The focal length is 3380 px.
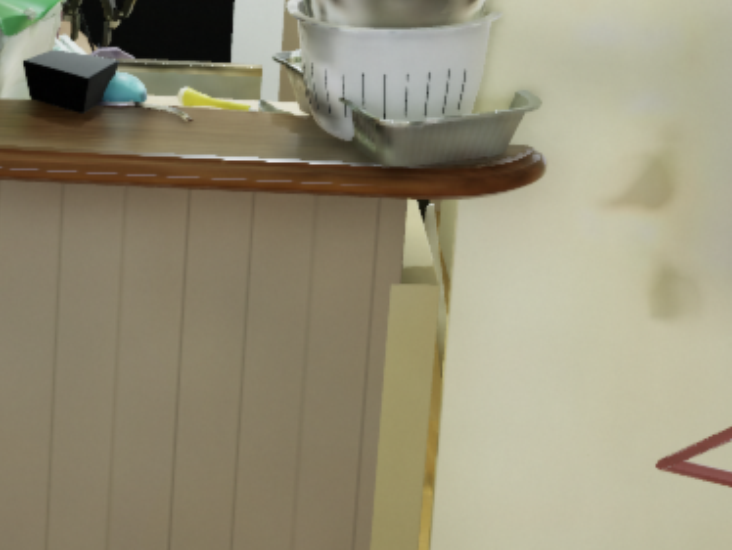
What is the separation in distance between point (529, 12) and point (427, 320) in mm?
408

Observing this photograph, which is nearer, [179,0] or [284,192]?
[284,192]

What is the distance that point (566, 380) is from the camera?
4362 millimetres

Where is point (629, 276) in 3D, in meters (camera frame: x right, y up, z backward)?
(0.336, -0.002, -4.322)

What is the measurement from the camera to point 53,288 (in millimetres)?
4222

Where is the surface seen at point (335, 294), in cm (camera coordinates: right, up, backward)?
(-3.8, -2.5, -424.9)

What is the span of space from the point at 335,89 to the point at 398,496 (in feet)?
1.817

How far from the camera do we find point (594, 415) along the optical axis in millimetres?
4380

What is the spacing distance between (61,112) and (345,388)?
1.642 feet

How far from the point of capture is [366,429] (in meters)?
4.310

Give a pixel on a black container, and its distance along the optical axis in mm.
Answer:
(73, 73), 4232 mm

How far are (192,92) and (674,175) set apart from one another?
0.875 metres

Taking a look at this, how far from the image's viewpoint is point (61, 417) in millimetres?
4278

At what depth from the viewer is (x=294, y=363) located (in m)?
4.275

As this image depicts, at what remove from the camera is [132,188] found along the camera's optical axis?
4.187m

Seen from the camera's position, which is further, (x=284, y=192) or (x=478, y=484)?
(x=478, y=484)

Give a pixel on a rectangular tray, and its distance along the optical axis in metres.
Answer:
(457,145), 4.138 metres

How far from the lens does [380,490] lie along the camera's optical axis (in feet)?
14.233

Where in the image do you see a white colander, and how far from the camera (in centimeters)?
[343, 63], 412.5 centimeters
